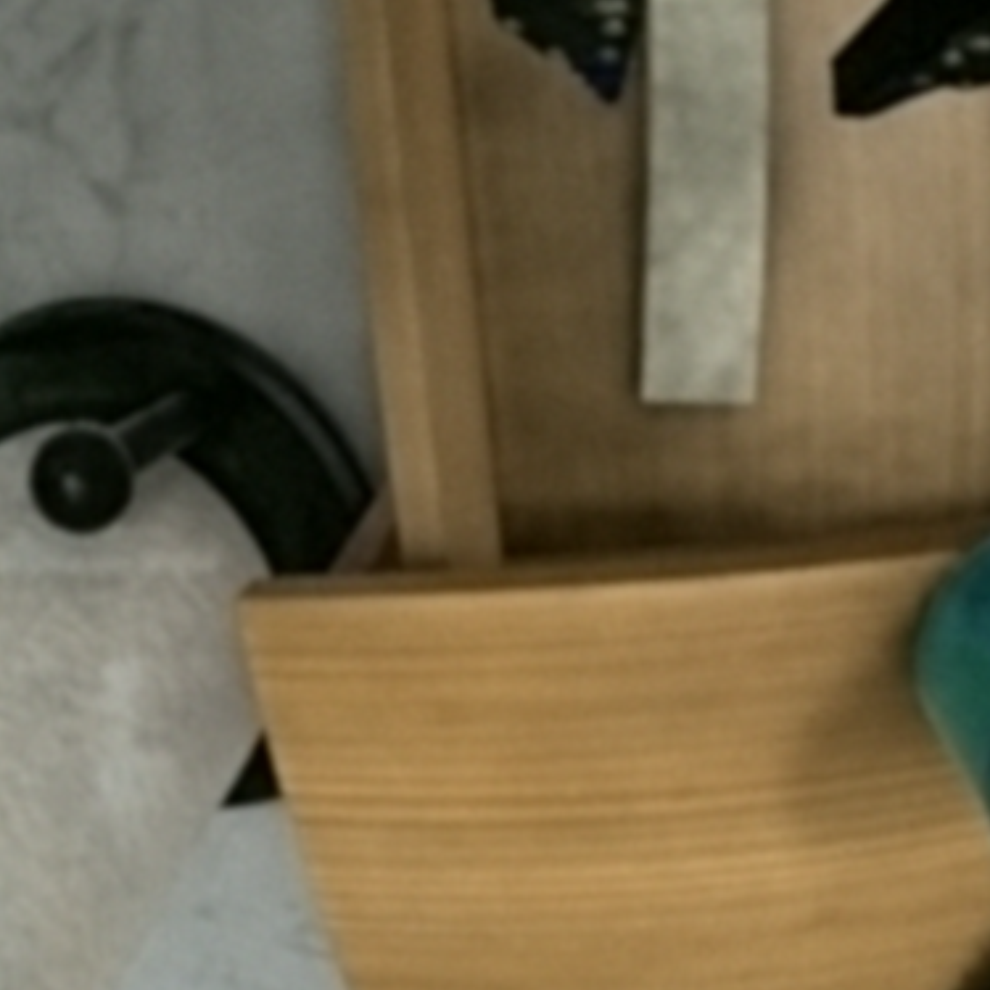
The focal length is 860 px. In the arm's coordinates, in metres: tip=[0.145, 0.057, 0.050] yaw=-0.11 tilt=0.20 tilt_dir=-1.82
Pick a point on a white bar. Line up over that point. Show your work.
White bar: pixel (724, 1)
Going straight down, the gripper lands at: (704, 97)
Error right in the image ≈ 0.005 m
Error up in the image ≈ 0.026 m
Image right, in the arm's axes = (cos(yaw), sin(yaw)) = (cos(-0.11), sin(-0.11)) = (0.994, -0.110)
Image up, in the arm's axes = (-sin(yaw), cos(yaw)) = (0.110, 0.994)
Move = error right × image right + error up × image up = 0.005 × (0.994, -0.110) + 0.026 × (0.110, 0.994) = (0.008, 0.025) m
Goal = tip + move = (0.145, 0.057) + (0.008, 0.025) = (0.153, 0.082) m
Length of the move = √(0.008² + 0.025²) = 0.026 m
Already lined up (within 0.02 m)? 0.026 ≥ 0.02, so no
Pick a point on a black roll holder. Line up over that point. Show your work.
Black roll holder: pixel (217, 423)
Going straight down, the gripper lands at: (704, 97)
Error right in the image ≈ -0.146 m
Error up in the image ≈ -0.099 m
Image right, in the arm's axes = (cos(yaw), sin(yaw)) = (cos(-0.11), sin(-0.11)) = (0.994, -0.110)
Image up, in the arm's axes = (-sin(yaw), cos(yaw)) = (0.110, 0.994)
Move = error right × image right + error up × image up = -0.146 × (0.994, -0.110) + (-0.099) × (0.110, 0.994) = (-0.156, -0.082) m
Goal = tip + move = (0.145, 0.057) + (-0.156, -0.082) = (-0.011, -0.025) m
Length of the move = √((-0.156)² + (-0.082)²) = 0.176 m
Already lined up (within 0.02 m)? 0.176 ≥ 0.02, so no
